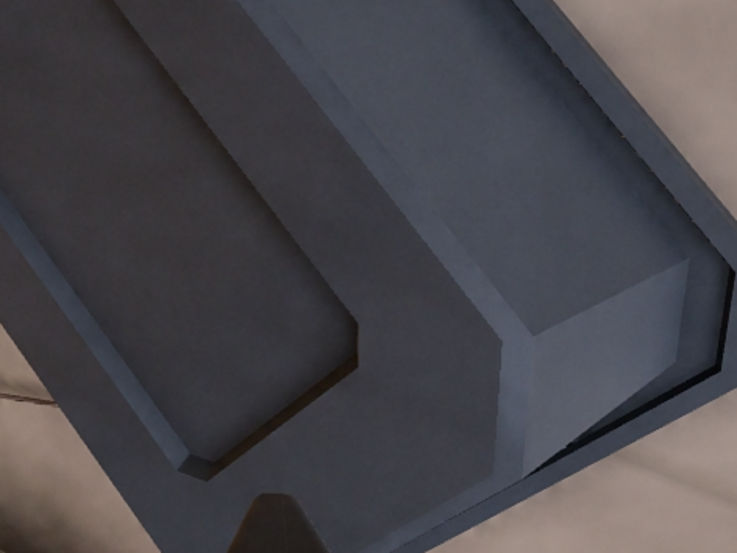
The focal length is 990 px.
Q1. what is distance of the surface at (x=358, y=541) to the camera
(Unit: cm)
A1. It's 16.4 cm away.

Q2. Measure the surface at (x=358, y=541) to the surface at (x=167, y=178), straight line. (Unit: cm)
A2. Looks like 6.8 cm.

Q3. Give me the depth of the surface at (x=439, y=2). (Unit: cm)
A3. About 17.1 cm from the camera.

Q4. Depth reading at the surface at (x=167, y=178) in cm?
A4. Around 16.5 cm.

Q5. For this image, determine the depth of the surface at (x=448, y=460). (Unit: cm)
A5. 15.0 cm.

